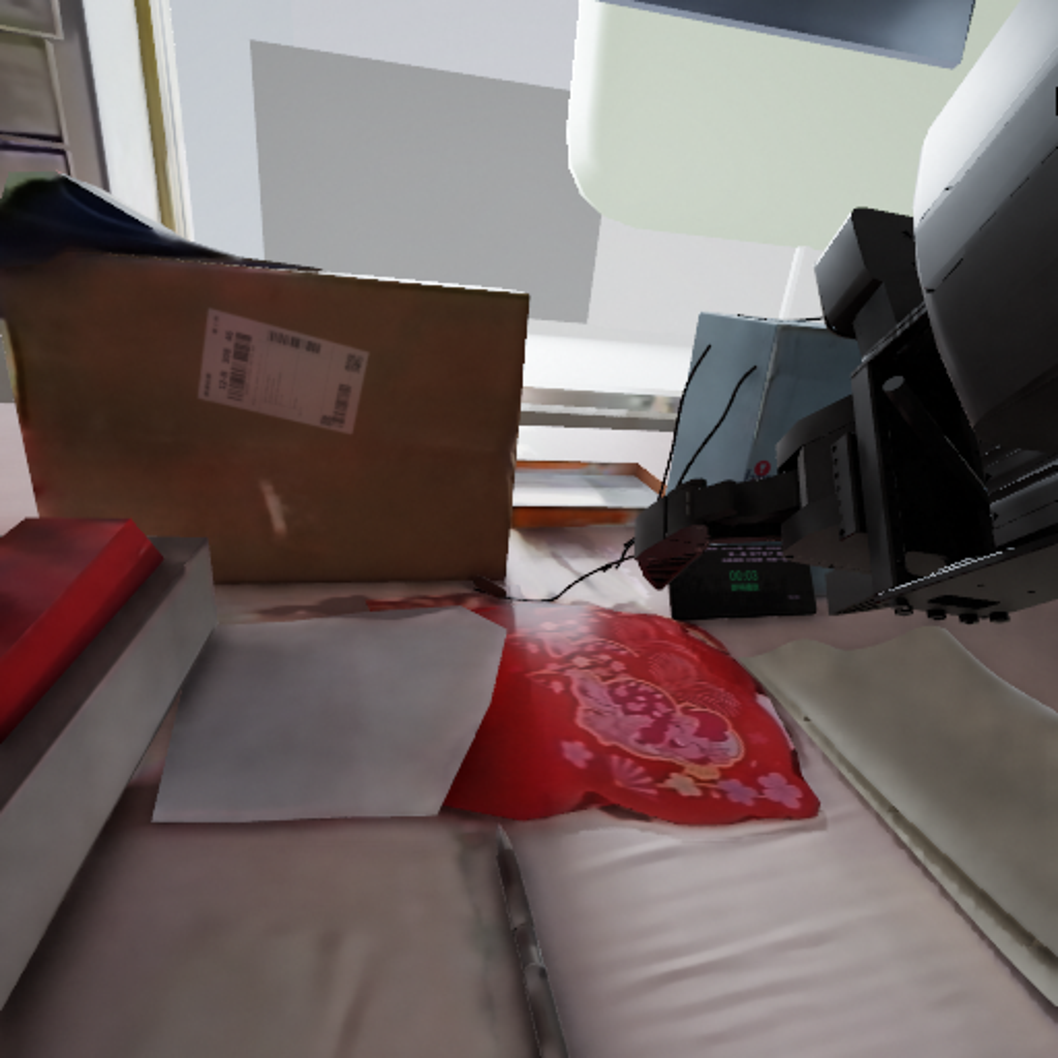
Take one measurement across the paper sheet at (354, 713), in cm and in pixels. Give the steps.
Physical span ≈ 19.7 cm
Endpoints: (176, 720), (487, 709)
Apparent span = √((487 − 176)² + (720 − 709)²) = 311 px
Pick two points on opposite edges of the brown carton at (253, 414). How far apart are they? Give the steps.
Physical span ≈ 27.1 cm
Endpoints: (239, 584), (266, 268)
Apparent span = √((266 − 239)² + (584 − 268)²) = 317 px
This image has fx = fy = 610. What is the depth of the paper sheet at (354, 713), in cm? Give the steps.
Depth = focal length × physical span / apparent span = 610 × 19.7 / 311 = 38.6 cm
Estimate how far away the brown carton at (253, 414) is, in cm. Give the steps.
Depth = focal length × physical span / apparent span = 610 × 27.1 / 317 = 52.1 cm
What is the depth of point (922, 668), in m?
0.51
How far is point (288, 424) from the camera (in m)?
0.51
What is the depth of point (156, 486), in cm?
50.9
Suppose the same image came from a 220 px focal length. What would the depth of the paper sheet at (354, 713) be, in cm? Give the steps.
Depth = focal length × physical span / apparent span = 220 × 19.7 / 311 = 13.9 cm
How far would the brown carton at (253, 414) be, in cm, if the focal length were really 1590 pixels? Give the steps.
Depth = focal length × physical span / apparent span = 1590 × 27.1 / 317 = 135.9 cm
